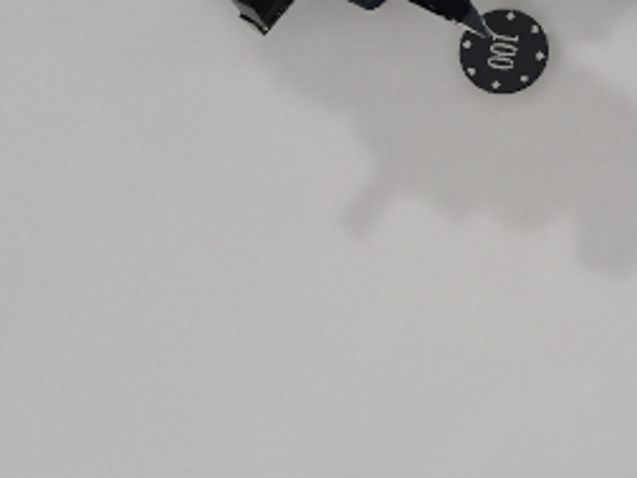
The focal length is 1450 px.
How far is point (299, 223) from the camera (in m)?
0.61
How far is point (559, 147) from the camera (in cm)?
61.1
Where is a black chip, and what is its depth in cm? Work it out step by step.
Position in the image: (516, 46)
Edges: (460, 51), (547, 51)
Size in pixels = 547 - 460 = 87 px
Real size ≈ 3.8 cm
Depth = focal length * real size / size in pixels = 1450 * 3.8 / 87 = 63.3 cm
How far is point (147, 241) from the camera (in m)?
0.62
